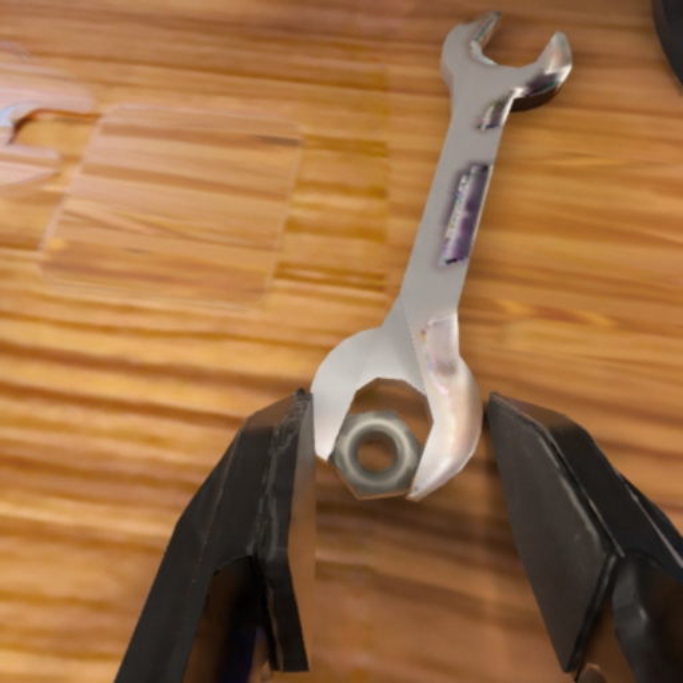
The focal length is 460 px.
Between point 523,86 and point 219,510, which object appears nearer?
point 219,510

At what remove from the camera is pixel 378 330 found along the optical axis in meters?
0.11

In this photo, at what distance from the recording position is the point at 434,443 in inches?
4.01

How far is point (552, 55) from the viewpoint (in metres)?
0.15

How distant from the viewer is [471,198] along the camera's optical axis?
0.427ft

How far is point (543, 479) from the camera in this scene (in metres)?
0.07

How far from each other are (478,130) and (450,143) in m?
0.01

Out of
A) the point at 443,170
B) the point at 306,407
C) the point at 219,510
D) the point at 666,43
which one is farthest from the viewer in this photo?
the point at 666,43

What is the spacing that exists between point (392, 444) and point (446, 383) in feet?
0.06

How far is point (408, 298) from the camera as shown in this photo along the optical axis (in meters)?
0.12

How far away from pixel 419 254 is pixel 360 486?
0.205ft

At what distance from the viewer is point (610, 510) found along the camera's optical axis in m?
0.06

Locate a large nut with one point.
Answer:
(374, 483)

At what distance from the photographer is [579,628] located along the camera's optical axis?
0.206 feet

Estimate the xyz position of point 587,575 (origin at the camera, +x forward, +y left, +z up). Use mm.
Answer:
(60, -32, -31)

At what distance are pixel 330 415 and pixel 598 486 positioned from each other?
5.6cm

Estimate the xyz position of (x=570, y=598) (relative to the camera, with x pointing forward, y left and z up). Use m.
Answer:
(0.065, -0.033, -0.037)

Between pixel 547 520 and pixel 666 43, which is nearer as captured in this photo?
pixel 547 520
